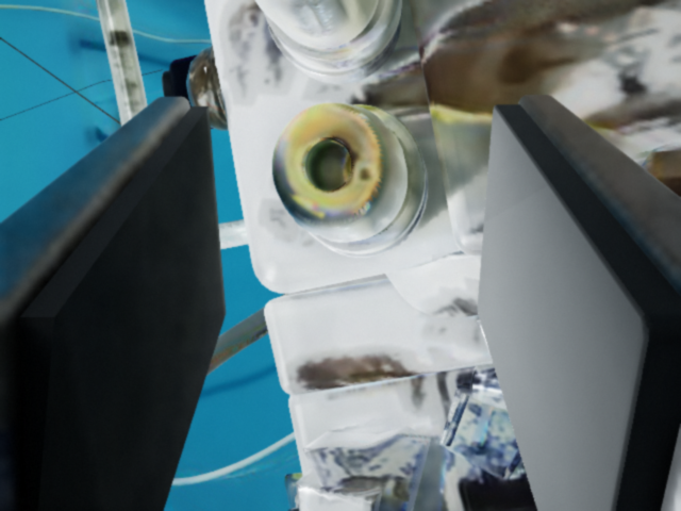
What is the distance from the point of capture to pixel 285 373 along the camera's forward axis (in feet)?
0.447

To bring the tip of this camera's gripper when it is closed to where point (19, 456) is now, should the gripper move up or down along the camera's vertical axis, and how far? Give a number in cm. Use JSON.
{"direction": "down", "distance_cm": 1.7}

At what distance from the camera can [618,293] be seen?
0.046 meters

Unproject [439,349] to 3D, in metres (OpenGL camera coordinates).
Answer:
(0.018, -0.017, -0.133)

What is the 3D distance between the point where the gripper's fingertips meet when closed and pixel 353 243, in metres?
0.016

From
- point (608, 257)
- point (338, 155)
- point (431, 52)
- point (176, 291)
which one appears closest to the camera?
point (608, 257)

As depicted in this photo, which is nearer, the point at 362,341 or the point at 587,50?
the point at 587,50

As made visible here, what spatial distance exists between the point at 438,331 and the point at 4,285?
9.7cm

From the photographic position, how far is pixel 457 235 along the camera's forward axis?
11.5 centimetres

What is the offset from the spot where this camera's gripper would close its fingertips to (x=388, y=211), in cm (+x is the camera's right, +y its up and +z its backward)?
(0.5, 0.0, -0.2)

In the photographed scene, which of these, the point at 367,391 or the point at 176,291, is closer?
the point at 176,291

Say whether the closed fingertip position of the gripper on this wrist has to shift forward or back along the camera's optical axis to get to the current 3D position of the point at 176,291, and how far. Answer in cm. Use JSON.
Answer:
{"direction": "back", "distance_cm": 2.2}

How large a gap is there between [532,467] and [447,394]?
2.66 inches

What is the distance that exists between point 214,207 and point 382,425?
0.210 feet

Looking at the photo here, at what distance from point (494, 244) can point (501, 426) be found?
2.25 inches

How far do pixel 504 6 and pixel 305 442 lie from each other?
8.4cm

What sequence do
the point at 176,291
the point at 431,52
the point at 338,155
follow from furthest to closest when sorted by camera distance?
the point at 431,52, the point at 338,155, the point at 176,291

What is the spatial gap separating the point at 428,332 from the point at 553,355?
7.2 cm

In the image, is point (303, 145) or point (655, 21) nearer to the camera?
point (303, 145)

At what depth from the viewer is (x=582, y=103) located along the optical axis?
0.111 m

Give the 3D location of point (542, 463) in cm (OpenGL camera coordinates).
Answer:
(1.8, -1.8, -6.5)

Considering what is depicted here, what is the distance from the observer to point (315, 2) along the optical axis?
0.297 feet

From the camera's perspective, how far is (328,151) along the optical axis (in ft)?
0.306

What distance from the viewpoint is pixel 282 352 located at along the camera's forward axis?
0.447ft

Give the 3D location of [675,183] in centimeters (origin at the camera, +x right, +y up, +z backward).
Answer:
(4.9, 1.0, -10.8)

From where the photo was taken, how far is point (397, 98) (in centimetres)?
12.2

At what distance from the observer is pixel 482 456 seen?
5.27 inches
